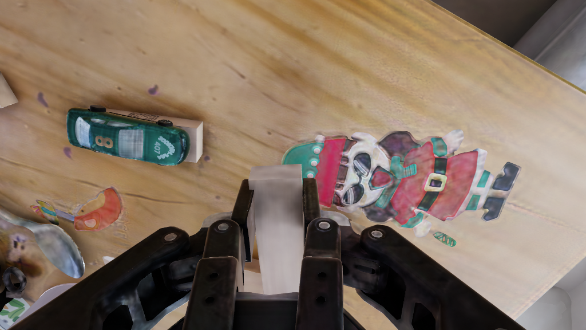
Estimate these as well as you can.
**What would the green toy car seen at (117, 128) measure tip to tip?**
0.074 meters.

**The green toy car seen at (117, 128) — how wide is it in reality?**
0.026 meters.

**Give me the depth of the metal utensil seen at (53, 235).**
0.274 meters.

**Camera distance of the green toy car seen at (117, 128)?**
0.200 meters.

